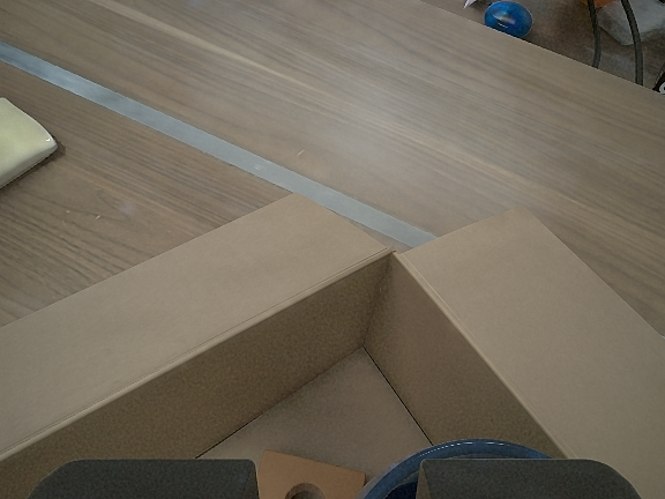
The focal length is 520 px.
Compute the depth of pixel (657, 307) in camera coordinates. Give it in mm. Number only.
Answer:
369
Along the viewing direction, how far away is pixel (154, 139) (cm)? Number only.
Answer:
42.4
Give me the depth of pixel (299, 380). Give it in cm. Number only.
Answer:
30.8
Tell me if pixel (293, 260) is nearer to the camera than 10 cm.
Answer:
No
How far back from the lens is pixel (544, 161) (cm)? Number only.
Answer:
43.3
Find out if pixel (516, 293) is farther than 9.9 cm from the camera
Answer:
Yes
